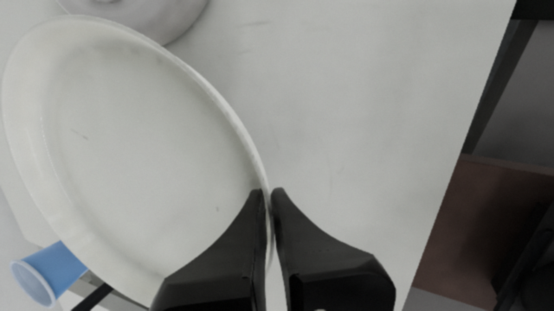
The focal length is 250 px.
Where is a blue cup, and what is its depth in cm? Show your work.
Location: (54, 275)
Edge pixels: (30, 254), (66, 290)
Size in the image = sqrt((66 - 30)**2 + (290 - 254)**2) = 51 px
Real size ~ 5.8 cm
Depth = focal length * real size / size in the image = 250 * 5.8 / 51 = 28.4 cm
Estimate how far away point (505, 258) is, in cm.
18.9
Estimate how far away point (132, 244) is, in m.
0.188
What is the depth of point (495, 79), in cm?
18.2
